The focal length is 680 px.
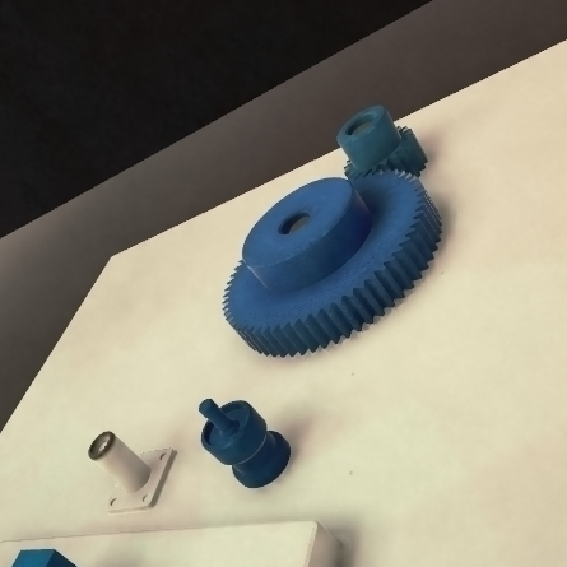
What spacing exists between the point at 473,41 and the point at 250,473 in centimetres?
19.8

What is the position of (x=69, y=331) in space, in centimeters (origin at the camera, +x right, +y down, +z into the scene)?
(-9.1, 2.0, 28.2)

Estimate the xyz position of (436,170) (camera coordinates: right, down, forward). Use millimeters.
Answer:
(42, -31, 202)

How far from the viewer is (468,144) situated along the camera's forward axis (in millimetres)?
203

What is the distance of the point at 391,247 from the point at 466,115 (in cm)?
7.1

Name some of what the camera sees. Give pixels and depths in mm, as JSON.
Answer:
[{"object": "large blue round gear", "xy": [367, 231], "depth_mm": 176}, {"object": "small blue gear", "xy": [398, 153], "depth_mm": 201}, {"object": "small blue stepped cylinder", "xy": [256, 446], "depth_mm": 139}]

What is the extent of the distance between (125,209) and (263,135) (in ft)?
0.33

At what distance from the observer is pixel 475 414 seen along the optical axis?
0.13 meters

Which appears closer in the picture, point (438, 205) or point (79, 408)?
point (438, 205)

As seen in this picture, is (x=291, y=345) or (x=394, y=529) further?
(x=291, y=345)

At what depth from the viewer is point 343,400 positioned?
5.92 inches

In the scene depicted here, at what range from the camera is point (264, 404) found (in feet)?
0.54

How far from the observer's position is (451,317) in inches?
5.95

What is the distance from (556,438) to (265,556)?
0.171 feet

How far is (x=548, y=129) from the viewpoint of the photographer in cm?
18.5

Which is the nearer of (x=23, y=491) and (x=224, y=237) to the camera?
(x=23, y=491)

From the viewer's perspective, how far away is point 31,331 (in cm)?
33.5

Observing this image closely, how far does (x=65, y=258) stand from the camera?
39.6cm
